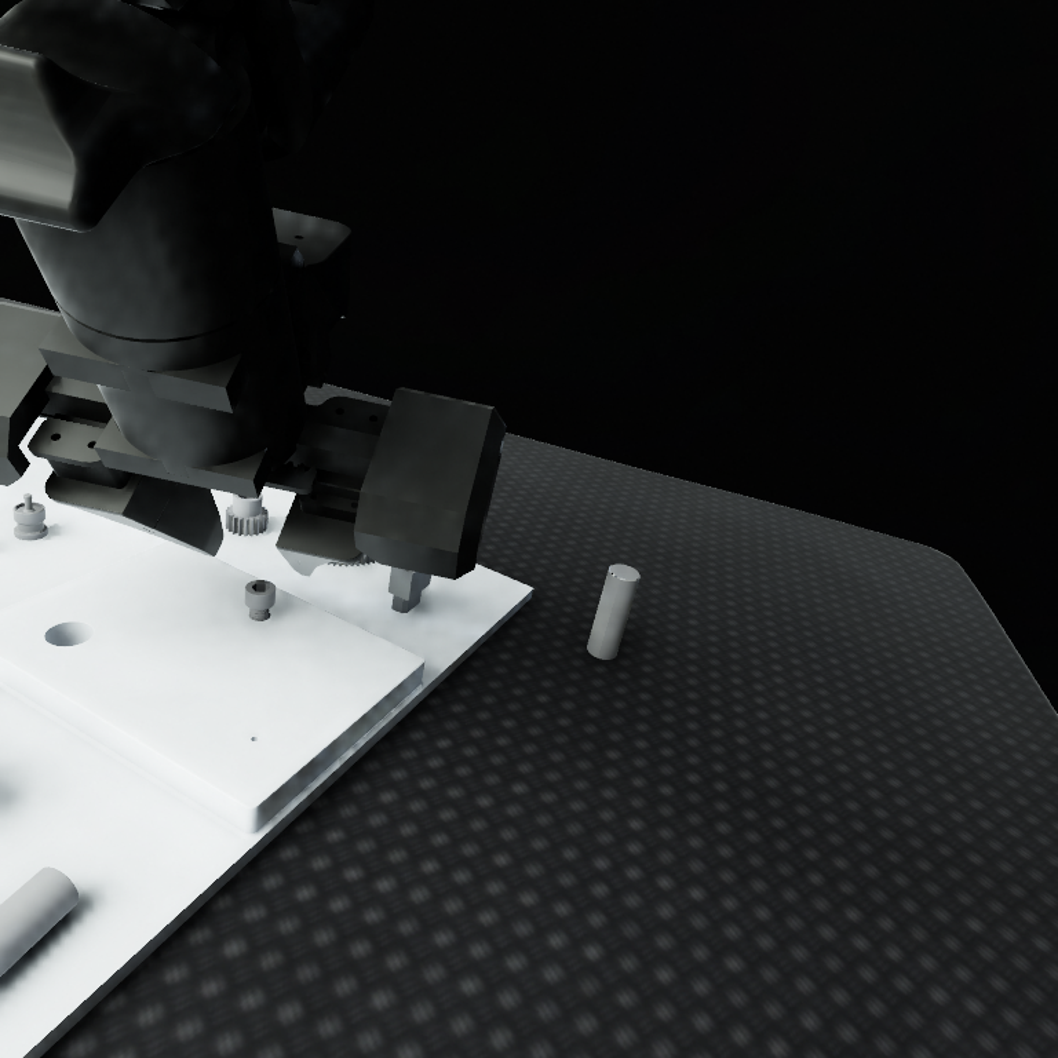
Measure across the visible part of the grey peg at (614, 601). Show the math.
True size: about 5.1 cm
Edge pixels: (598, 658), (626, 565)
Size in the image = sqrt((626 - 598)^2 + (658 - 565)^2) = 97 px
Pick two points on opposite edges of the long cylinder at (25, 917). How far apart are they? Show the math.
True size: about 1.4 cm
Edge pixels: (7, 898), (42, 935)
Size in the image = sqrt((42 - 7)^2 + (935 - 898)^2) = 51 px
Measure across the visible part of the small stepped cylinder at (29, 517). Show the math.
True size: about 2.4 cm
Edge pixels: (28, 493), (31, 541)
Size in the image = sqrt((31 - 28)^2 + (541 - 493)^2) = 48 px
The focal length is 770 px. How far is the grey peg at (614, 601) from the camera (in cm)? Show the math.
Distance from the camera = focal length * true size / size in the image = 770 * 5.1 / 97 = 40.5 cm
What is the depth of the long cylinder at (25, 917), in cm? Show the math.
Distance from the camera = focal length * true size / size in the image = 770 * 1.4 / 51 = 21.1 cm
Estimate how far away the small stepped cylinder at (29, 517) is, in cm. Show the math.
Distance from the camera = focal length * true size / size in the image = 770 * 2.4 / 48 = 38.5 cm
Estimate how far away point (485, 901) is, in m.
0.26
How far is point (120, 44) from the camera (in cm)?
14.9
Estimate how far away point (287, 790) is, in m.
0.27
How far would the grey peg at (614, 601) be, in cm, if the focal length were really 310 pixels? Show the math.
Distance from the camera = focal length * true size / size in the image = 310 * 5.1 / 97 = 16.3 cm
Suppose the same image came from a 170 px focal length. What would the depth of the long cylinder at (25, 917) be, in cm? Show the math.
Distance from the camera = focal length * true size / size in the image = 170 * 1.4 / 51 = 4.7 cm
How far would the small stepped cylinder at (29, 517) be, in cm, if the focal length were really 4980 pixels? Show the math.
Distance from the camera = focal length * true size / size in the image = 4980 * 2.4 / 48 = 249.0 cm
